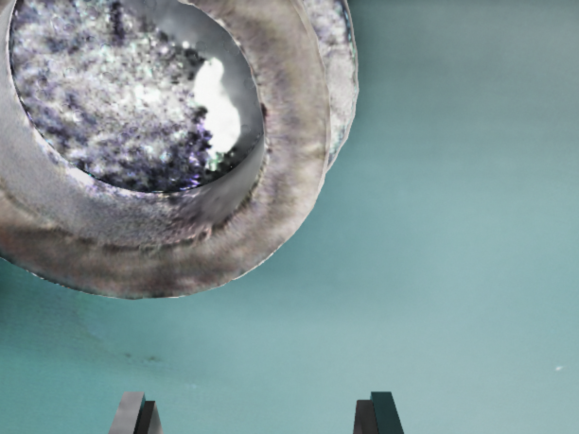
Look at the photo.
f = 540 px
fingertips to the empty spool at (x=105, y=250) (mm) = 58
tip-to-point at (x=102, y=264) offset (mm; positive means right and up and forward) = -41, 13, 38
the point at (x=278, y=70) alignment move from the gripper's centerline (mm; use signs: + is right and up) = 4, 62
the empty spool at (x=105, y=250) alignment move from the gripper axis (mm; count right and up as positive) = -39, 17
